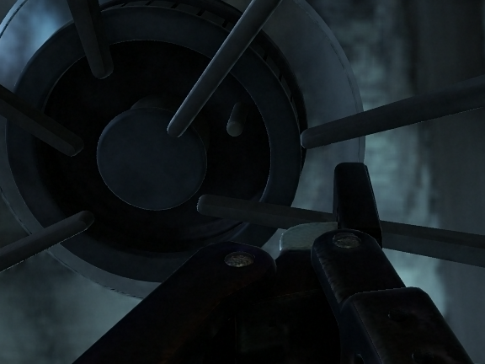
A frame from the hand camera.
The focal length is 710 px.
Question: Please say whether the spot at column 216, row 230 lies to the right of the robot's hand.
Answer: No

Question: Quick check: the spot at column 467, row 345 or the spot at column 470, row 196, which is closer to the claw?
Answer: spot at column 470, row 196

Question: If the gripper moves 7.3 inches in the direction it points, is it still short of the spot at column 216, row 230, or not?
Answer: No

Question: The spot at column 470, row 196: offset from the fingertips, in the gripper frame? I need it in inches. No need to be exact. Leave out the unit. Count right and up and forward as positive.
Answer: 2, -2, 5

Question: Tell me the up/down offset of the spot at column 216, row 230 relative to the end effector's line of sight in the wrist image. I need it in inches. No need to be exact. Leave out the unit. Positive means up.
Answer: -3

